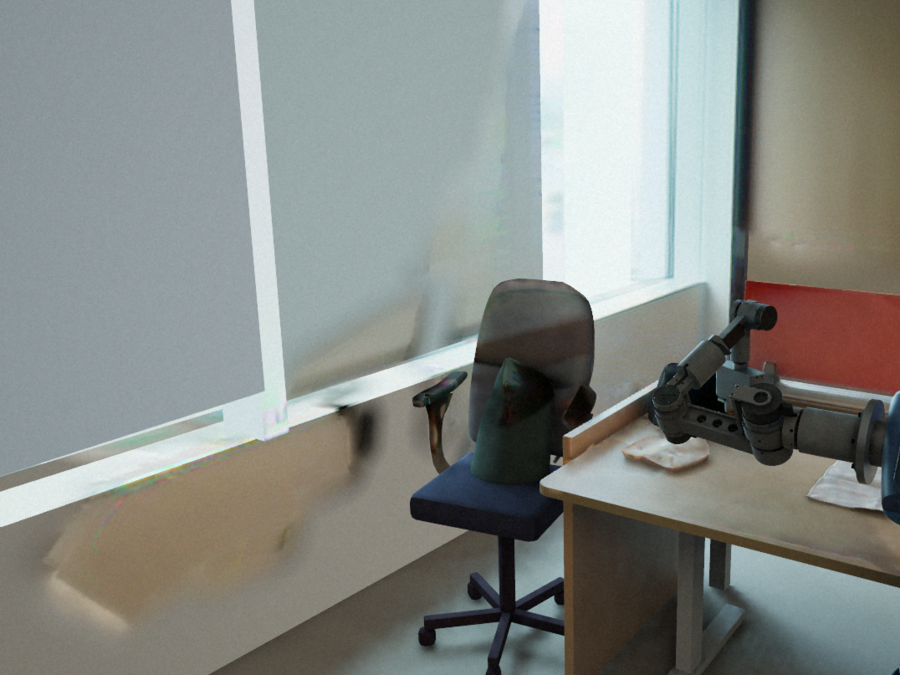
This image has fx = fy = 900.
Q1. Tell me the distance from the viewpoint to the dark green tapered cylinder. Measure in feet.
A1. roughly 9.1 feet

Q2. Edge to edge, how wide is the dark green tapered cylinder in feet?
A2. roughly 0.7 feet

Q3. Longest visible extent of the dark green tapered cylinder in feet?
A3. roughly 1.2 feet

